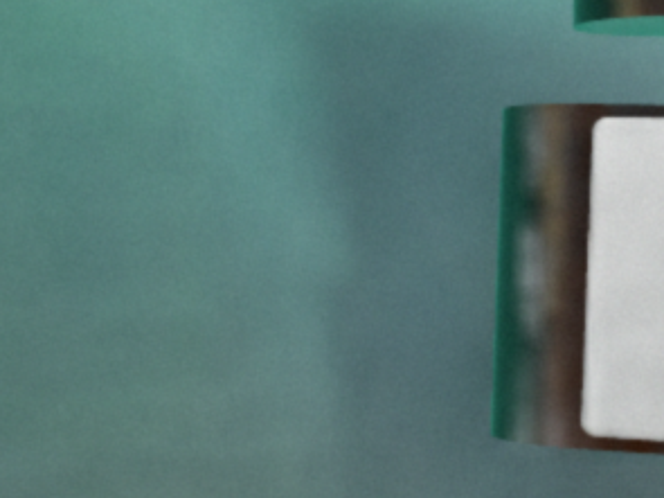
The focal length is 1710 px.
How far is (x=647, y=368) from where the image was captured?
0.139 metres

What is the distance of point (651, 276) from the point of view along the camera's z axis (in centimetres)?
13.9

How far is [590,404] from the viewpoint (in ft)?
0.459

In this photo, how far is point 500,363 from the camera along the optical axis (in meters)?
0.148

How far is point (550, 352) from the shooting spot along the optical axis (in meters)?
0.143

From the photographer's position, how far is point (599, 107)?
0.142 metres

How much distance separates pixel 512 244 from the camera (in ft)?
0.481

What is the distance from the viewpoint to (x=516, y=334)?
0.146 metres
